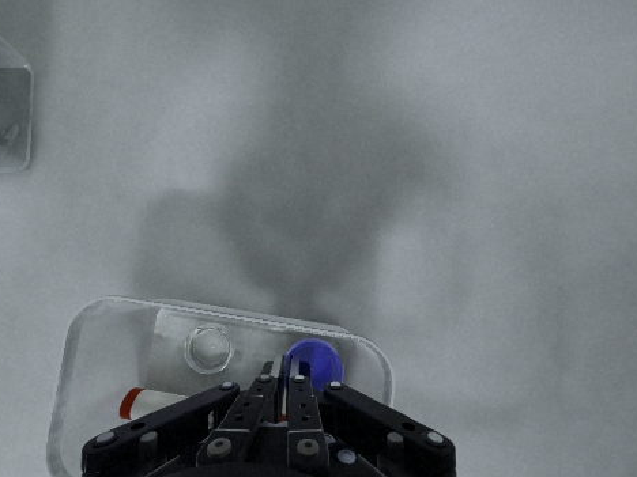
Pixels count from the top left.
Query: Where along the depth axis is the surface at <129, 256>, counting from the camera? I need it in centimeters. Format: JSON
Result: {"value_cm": 18.0}
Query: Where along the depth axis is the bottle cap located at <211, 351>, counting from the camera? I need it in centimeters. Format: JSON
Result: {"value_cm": 17.3}
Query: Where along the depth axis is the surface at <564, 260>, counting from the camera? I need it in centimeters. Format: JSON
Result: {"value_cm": 19.3}
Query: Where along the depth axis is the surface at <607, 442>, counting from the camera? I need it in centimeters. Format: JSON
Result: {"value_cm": 18.3}
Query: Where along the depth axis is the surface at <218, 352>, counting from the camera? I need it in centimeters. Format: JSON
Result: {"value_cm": 17.3}
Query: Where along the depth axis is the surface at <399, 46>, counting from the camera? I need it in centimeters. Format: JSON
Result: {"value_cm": 20.2}
